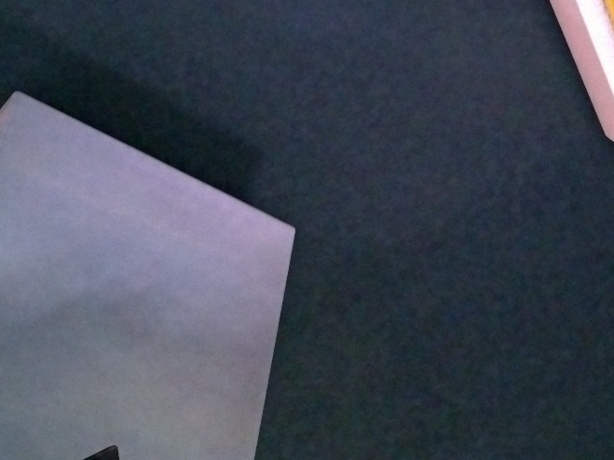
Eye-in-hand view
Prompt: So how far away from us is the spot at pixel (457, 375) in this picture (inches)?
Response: Approximately 11.7in.

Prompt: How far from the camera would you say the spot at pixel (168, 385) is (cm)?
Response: Approximately 19.1cm.

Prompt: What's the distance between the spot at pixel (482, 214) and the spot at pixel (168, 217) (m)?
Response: Approximately 0.105m.

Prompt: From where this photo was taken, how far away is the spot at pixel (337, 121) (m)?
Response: Approximately 0.247m.

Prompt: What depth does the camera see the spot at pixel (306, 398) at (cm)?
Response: Approximately 28.8cm.

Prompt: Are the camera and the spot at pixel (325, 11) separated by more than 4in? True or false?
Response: True.

